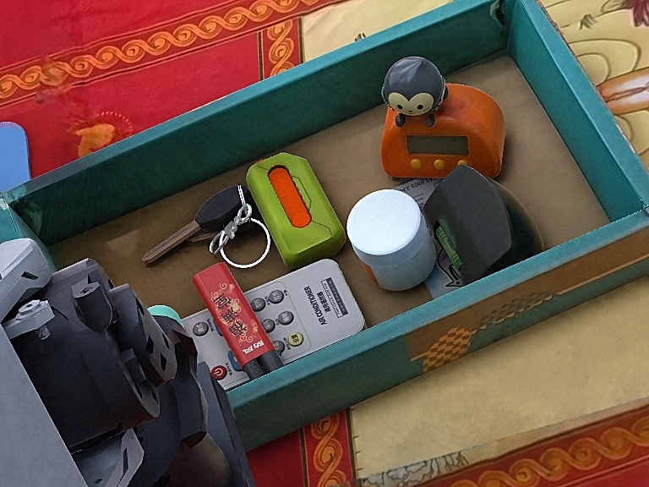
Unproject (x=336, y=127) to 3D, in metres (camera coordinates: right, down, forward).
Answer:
(0.007, -0.070, 0.992)

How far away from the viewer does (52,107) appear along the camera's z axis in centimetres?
103.8

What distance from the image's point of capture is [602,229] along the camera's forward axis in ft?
2.835

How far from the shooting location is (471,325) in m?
0.871

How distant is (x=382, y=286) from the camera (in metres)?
0.921

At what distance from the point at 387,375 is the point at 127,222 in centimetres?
19.8

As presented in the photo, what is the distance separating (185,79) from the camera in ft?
3.393

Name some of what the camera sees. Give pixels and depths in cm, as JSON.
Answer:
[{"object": "orange timer", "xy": [440, 119], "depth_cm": 92.3}, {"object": "red lighter", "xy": [251, 341], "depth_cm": 89.0}, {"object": "white pill bottle", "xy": [419, 270], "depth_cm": 91.0}]

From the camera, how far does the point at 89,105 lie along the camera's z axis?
1035 mm

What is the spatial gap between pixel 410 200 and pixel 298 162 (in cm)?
9.1

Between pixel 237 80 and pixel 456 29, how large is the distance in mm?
146

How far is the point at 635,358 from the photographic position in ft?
2.892

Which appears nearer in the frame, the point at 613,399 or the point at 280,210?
the point at 613,399

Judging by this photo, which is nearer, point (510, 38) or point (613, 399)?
point (613, 399)

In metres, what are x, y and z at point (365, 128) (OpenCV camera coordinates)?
(0.024, -0.069, 0.989)

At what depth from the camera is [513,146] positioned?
0.965 m

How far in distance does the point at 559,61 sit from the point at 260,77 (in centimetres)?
19.7

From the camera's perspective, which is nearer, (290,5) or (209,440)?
(209,440)
